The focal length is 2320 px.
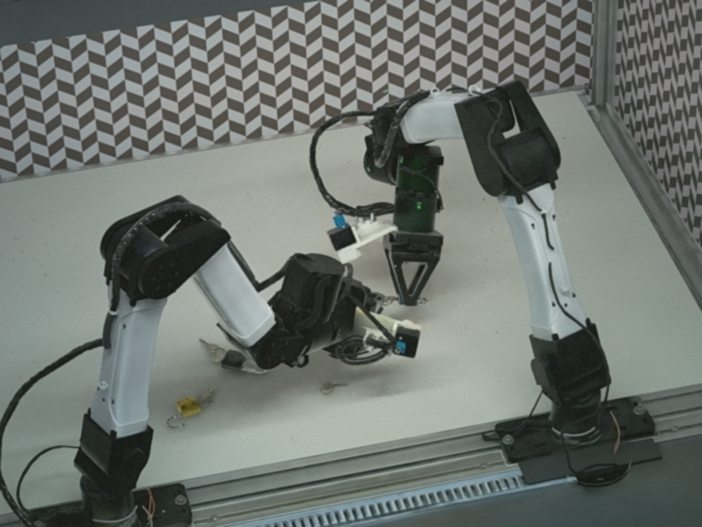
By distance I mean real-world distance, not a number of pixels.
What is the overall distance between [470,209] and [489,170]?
52.8 centimetres

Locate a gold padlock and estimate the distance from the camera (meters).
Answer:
[191,405], 3.031 meters

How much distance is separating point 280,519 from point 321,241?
0.560 m

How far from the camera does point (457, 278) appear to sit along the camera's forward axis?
3.242m

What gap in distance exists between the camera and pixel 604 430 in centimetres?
297.6

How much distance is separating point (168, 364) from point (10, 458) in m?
0.263

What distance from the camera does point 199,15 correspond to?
215.5 centimetres

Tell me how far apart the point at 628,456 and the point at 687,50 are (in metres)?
0.648

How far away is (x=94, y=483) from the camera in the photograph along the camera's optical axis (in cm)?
282.3

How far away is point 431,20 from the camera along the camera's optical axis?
3508 mm

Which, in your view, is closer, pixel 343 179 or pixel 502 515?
pixel 502 515

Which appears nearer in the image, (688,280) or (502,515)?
(502,515)

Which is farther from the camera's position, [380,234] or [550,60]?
[550,60]

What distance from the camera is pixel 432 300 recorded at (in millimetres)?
3205

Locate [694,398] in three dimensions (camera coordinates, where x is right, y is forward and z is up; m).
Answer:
(0.450, 3.033, -0.176)

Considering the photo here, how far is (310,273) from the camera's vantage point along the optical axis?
287.1 centimetres

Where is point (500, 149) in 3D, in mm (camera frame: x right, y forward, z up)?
(183, 2829, 139)

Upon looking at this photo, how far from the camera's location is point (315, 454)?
296.8cm
